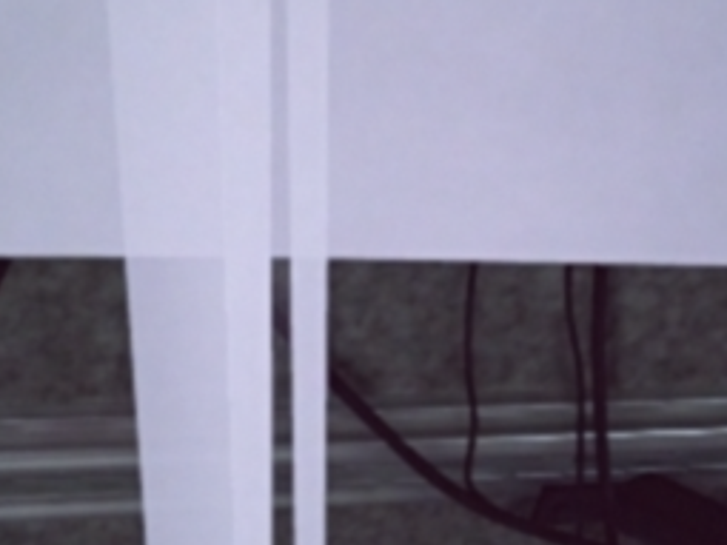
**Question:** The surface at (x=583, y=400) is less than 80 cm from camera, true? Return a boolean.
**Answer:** False

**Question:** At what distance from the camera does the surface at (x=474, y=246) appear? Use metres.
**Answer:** Seen from the camera, the surface at (x=474, y=246) lies at a depth of 0.392 m.

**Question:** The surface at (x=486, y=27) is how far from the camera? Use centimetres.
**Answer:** From where the picture was taken, the surface at (x=486, y=27) is about 36.1 cm away.

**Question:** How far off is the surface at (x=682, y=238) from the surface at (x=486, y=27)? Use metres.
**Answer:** The distance of the surface at (x=486, y=27) from the surface at (x=682, y=238) is about 0.077 m.

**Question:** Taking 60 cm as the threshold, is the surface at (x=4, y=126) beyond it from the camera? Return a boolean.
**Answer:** False

